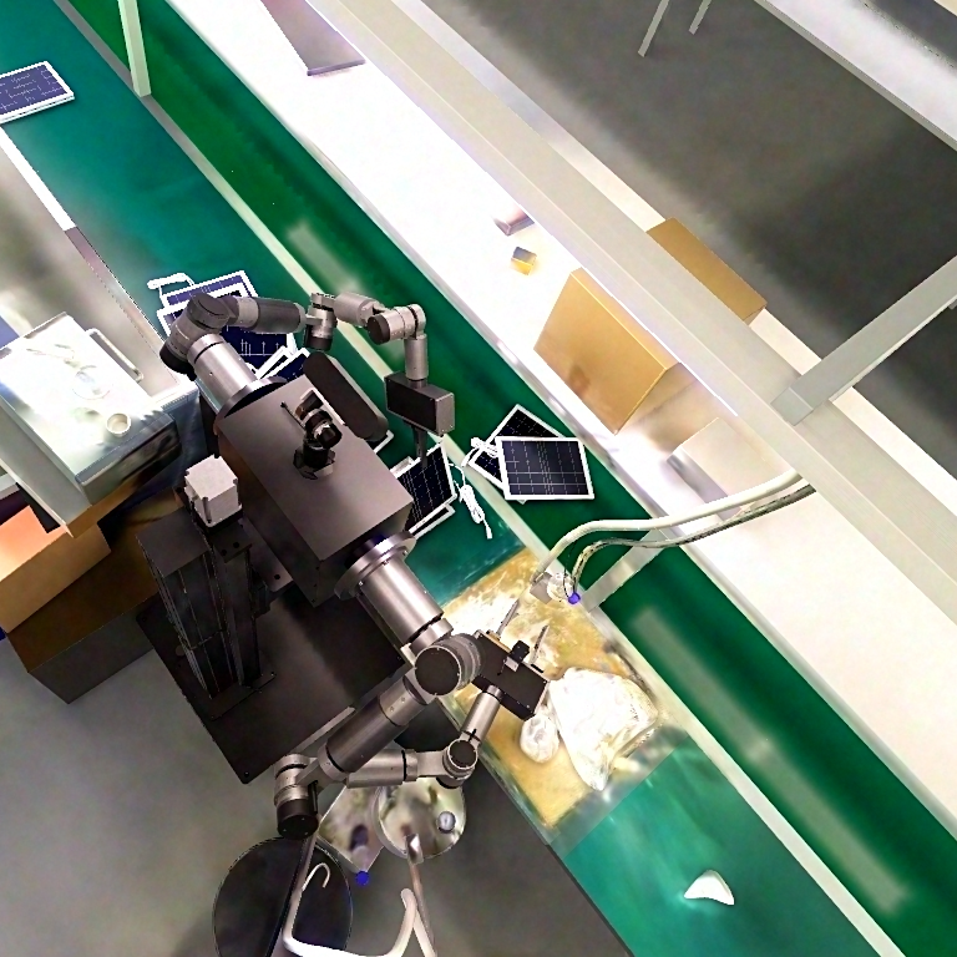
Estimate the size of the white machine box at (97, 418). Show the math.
Actual size ~ 38.7 cm
Opposite edges: (20, 336), (144, 469)
Size in the image = sqrt((144 - 20)**2 + (469 - 336)**2) = 182 px
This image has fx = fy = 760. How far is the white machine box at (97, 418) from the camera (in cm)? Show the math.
Depth = focal length * actual size / size in the image = 760 * 38.7 / 182 = 161.6 cm
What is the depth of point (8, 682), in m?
2.120
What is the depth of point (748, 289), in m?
1.288
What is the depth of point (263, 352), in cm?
183.4
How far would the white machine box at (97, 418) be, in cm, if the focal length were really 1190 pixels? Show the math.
Depth = focal length * actual size / size in the image = 1190 * 38.7 / 182 = 253.0 cm
